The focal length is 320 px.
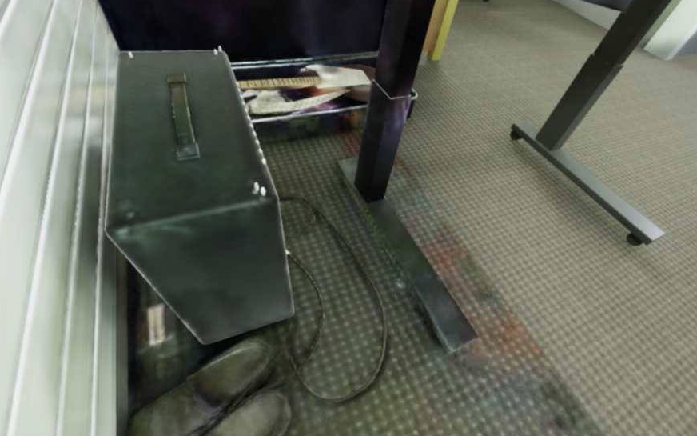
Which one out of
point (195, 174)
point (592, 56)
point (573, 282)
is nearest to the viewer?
point (195, 174)

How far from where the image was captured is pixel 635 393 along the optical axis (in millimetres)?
756

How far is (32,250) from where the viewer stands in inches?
16.16

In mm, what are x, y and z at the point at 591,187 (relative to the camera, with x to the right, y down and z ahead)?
(887, -109, 1115)

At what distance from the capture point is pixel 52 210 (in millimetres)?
477

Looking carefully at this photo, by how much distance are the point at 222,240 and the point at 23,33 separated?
0.460 metres

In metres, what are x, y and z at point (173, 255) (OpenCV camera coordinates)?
(-0.250, 0.054, 0.474)

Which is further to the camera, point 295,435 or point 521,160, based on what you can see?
point 521,160

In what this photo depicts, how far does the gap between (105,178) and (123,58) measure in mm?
249

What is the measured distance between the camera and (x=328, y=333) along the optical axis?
2.567 ft

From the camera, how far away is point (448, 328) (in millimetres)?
736

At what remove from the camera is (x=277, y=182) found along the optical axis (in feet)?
3.547

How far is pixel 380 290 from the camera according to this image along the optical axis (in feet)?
2.841

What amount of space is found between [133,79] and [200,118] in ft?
0.558

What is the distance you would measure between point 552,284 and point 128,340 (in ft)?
3.670

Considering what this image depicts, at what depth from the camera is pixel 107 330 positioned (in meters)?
0.541

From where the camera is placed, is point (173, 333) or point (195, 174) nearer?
point (195, 174)

